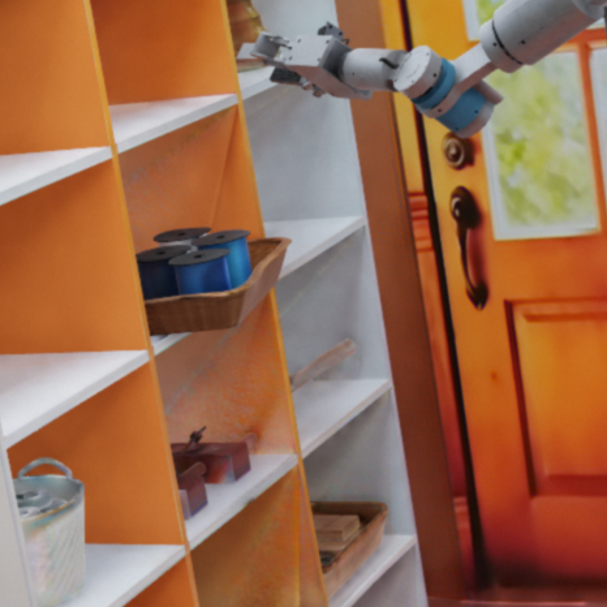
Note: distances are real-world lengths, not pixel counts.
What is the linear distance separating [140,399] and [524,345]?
1286 millimetres

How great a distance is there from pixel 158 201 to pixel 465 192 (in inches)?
34.73

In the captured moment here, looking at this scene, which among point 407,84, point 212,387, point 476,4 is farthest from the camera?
point 476,4

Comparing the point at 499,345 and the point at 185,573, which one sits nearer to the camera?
the point at 185,573

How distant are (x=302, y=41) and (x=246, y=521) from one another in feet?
4.076

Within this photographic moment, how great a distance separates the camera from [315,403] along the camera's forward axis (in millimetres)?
3694

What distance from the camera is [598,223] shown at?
4.006 meters

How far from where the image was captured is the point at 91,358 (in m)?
3.009

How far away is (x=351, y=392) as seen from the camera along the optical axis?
12.215 feet

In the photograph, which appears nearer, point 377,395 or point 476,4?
point 377,395

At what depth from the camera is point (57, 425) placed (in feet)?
10.214

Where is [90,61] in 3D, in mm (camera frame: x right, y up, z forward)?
(-295, 335, 2918)

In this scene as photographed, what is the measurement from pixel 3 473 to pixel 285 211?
1206 millimetres

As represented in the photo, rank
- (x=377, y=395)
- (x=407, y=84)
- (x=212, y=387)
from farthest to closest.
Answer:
(x=377, y=395)
(x=212, y=387)
(x=407, y=84)

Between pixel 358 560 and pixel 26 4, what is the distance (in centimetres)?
125.7

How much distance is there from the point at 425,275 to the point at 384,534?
0.579m

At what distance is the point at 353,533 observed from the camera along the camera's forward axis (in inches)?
149.58

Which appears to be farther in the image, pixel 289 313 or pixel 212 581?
pixel 289 313

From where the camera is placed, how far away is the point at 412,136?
409.7 centimetres

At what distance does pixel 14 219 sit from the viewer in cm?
304.4

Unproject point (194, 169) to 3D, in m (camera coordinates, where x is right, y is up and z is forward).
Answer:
(-0.174, 0.213, 3.356)

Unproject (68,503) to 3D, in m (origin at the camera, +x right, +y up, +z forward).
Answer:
(-0.324, -0.275, 2.888)

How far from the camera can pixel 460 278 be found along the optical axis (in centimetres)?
414.3
